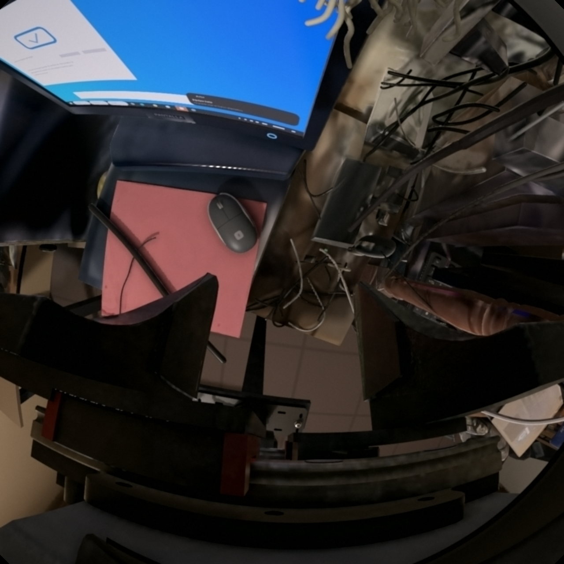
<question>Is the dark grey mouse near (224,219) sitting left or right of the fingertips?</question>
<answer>I'm going with left.</answer>
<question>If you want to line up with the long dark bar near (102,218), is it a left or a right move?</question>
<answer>For the long dark bar near (102,218), it's left.</answer>
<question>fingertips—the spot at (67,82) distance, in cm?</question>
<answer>39.6 cm.</answer>
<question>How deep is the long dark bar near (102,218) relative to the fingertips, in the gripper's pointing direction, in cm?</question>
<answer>About 20.2 cm.</answer>
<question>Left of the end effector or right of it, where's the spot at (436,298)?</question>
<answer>For the spot at (436,298), it's right.</answer>
